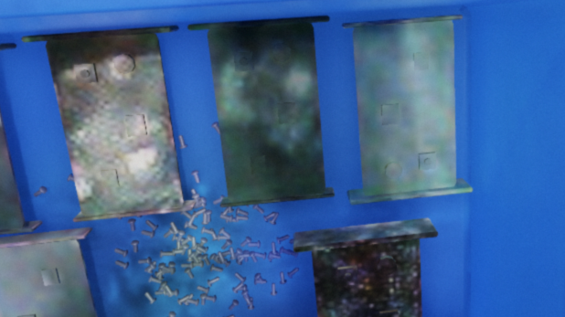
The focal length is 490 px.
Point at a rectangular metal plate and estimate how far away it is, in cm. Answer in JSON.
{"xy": [403, 58], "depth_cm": 16.5}
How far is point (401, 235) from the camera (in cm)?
15.1
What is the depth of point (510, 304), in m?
0.162
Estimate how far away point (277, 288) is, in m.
0.191
